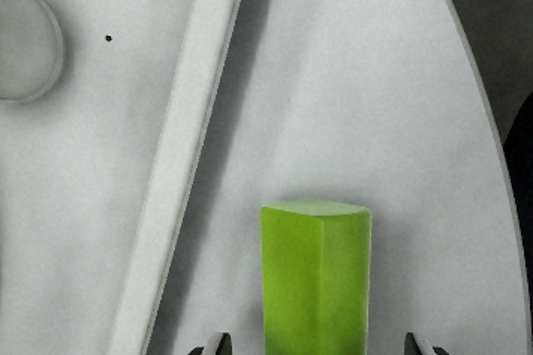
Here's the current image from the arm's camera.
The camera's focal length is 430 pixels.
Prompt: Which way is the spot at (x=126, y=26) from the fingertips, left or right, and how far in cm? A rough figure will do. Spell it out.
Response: seven centimetres to the left

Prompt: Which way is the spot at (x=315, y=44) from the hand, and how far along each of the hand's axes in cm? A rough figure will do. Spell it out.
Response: zero centimetres to the left, twelve centimetres up and four centimetres forward

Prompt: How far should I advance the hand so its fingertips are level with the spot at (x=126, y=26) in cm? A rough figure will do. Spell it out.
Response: three centimetres

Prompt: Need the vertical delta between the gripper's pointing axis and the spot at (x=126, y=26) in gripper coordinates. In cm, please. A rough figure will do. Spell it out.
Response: twelve centimetres up

